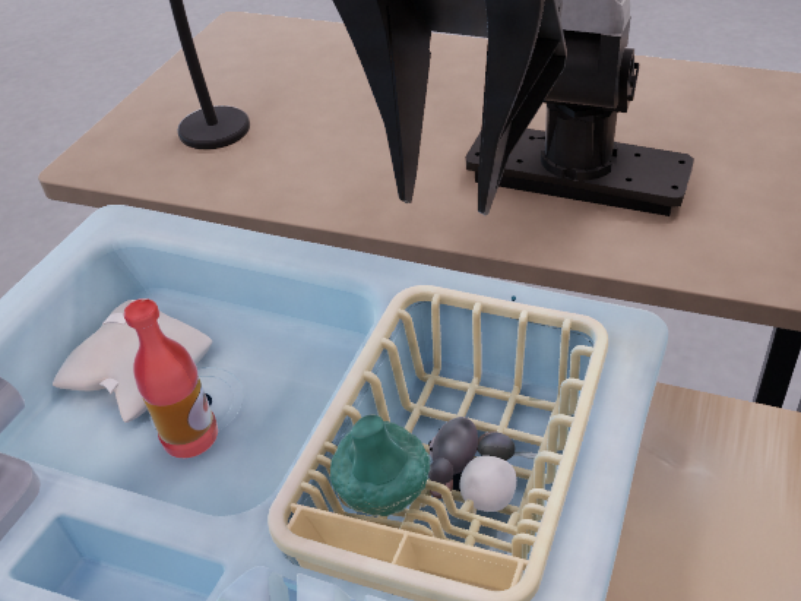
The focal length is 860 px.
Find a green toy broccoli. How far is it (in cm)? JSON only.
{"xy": [398, 459], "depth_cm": 41.0}
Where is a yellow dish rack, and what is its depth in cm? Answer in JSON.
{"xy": [464, 585], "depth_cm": 37.3}
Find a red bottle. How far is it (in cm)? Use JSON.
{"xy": [186, 424], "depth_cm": 48.7}
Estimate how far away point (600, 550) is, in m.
0.394
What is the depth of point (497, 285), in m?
0.529
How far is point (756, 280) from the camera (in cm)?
69.0
